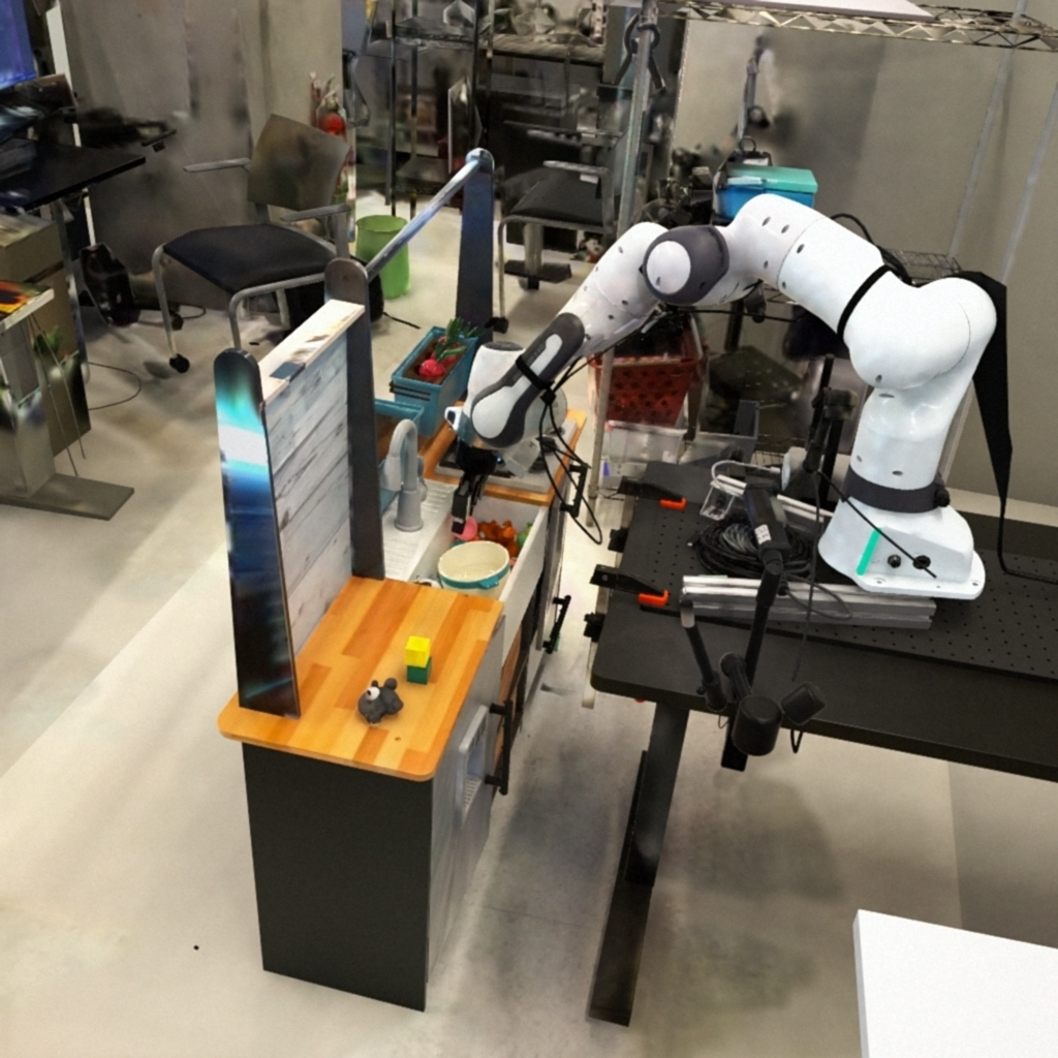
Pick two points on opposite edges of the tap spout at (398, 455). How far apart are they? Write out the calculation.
Physical span: about 10.6 cm
Opposite edges: (398, 423), (398, 490)
Span in pixels = 490 - 423 = 67 px
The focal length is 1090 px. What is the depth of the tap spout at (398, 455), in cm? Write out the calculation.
Distance = focal length * physical span / span in pixels = 1090 * 10.6 / 67 = 172.4 cm
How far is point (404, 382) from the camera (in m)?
1.997
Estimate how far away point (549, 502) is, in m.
1.984
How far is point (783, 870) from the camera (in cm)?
203.1
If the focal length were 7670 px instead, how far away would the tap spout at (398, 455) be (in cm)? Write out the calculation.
Distance = focal length * physical span / span in pixels = 7670 * 10.6 / 67 = 1213.5 cm
